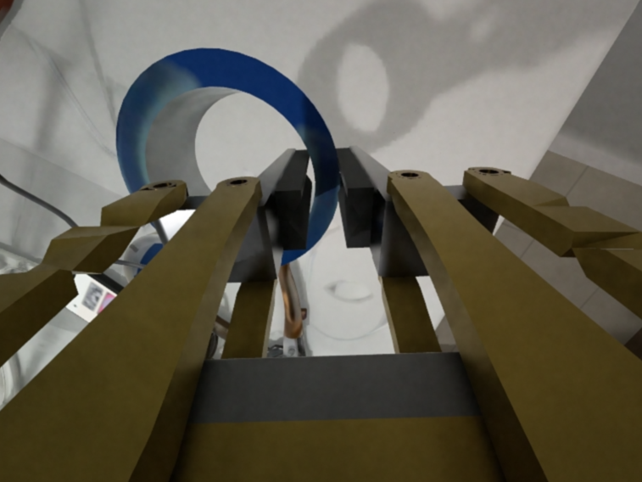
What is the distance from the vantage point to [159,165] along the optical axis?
11.9 cm

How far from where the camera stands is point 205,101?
125mm

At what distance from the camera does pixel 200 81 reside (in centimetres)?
9.3

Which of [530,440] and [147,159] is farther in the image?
[147,159]

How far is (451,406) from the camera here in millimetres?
18

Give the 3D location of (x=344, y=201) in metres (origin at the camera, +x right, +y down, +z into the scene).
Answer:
(0.010, -0.016, 0.097)

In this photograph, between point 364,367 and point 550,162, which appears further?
point 550,162

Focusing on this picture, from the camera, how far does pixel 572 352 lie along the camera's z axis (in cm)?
1.6

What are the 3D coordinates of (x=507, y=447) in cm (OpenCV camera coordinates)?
(1.1, 1.2, 1.4)

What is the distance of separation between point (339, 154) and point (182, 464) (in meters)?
0.11

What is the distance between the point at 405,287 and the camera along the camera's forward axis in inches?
2.44

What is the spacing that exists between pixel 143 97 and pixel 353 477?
0.13 m

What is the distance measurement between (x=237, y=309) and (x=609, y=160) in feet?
4.08

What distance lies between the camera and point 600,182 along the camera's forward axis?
0.90m

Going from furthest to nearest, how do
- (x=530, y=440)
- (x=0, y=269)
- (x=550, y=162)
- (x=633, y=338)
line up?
(x=633, y=338), (x=550, y=162), (x=0, y=269), (x=530, y=440)

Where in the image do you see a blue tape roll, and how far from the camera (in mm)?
[163, 154], 120 mm

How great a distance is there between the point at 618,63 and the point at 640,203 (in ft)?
3.10

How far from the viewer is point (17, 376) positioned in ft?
1.30
